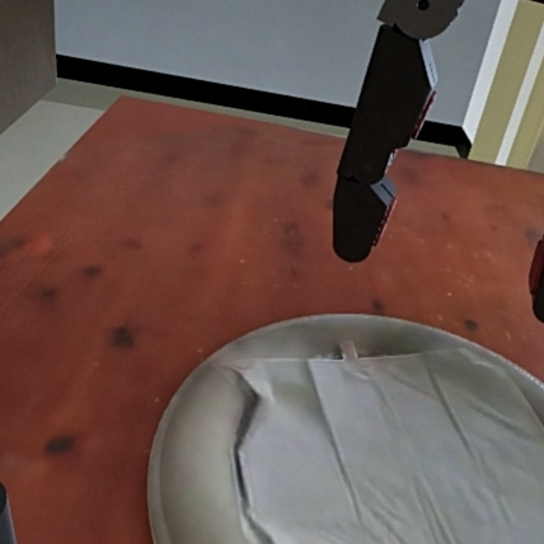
From the camera's viewpoint, the farther of the spot at 436,406 and the spot at 164,517 is the spot at 436,406.
From the camera's viewpoint, the farther of the spot at 519,403 and the spot at 501,484 is the spot at 519,403.
From the camera's viewpoint, the farther of the spot at 409,360 and the spot at 449,442 is the spot at 409,360.
The picture puts the spot at 528,417 at a depth of 0.340 metres.
The direct distance between the spot at 164,517 and the spot at 501,484 works out to 0.157 metres.
